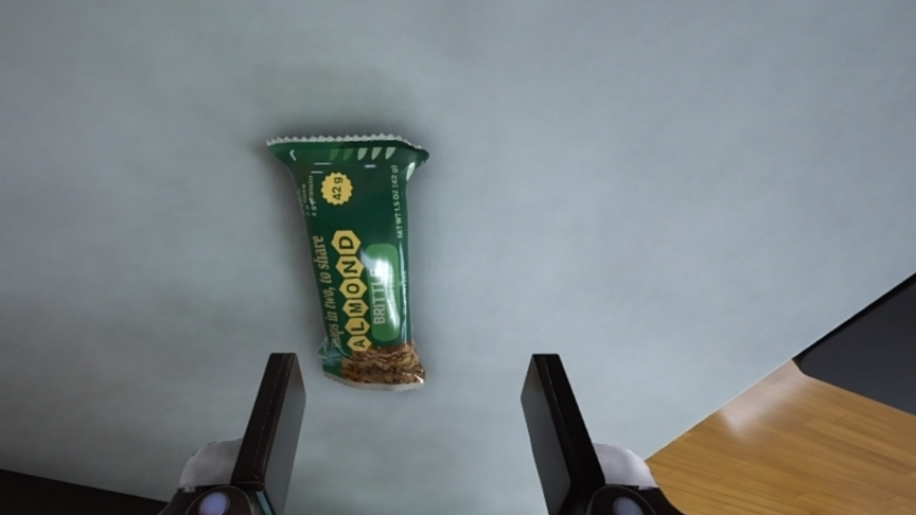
Question: What about the green candy bar at <366, 259>, within 3cm of the jaw tips?
Answer: nope

Question: What about the point at <839, 90>, within 9cm of the jaw tips?
Answer: nope

